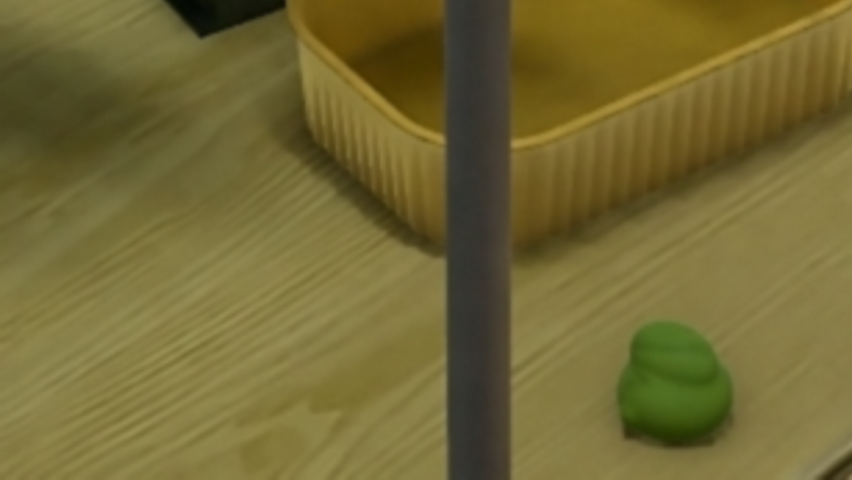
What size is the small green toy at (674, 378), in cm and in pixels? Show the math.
Physical size ≈ 4.8 cm
Opposite edges: (674, 322), (674, 440)
Size in pixels = 440 − 322 = 118 px
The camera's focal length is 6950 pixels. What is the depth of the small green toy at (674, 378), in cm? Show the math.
Depth = focal length × physical size / size in pixels = 6950 × 4.8 / 118 = 282.7 cm
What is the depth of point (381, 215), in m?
2.921
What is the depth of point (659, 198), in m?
2.935
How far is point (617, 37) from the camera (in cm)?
302.0
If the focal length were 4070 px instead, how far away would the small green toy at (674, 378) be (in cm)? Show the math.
Depth = focal length × physical size / size in pixels = 4070 × 4.8 / 118 = 165.6 cm
